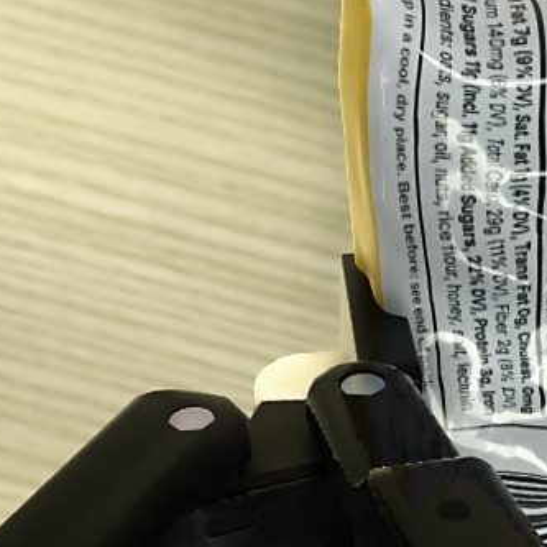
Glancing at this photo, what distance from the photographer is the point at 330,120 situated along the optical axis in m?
0.21

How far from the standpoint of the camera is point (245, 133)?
210 mm

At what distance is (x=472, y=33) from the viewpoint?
13.4cm

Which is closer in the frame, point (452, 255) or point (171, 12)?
point (452, 255)

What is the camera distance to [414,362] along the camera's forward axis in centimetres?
13.4

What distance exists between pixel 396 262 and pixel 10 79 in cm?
9.4

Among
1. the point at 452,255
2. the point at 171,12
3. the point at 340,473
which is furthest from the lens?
the point at 171,12

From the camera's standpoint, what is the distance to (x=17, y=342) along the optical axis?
22.6cm

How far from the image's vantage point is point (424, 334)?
0.475 feet

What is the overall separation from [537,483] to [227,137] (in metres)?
0.09

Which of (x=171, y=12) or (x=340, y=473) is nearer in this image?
(x=340, y=473)

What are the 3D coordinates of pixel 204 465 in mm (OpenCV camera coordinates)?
(-7, 18, 112)

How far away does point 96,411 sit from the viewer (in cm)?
23.2

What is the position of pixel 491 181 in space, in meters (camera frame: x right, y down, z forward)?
(0.025, -0.011, 0.135)

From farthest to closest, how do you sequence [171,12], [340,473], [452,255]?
[171,12] > [452,255] > [340,473]

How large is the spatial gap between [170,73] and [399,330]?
8.4 cm

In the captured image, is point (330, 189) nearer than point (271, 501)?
No

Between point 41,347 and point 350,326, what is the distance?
0.10m

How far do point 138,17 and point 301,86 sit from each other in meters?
0.03

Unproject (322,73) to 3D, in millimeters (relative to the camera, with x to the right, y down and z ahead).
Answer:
(9, -35, 206)

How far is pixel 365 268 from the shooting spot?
157 mm

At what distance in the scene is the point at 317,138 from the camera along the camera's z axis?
0.21 metres
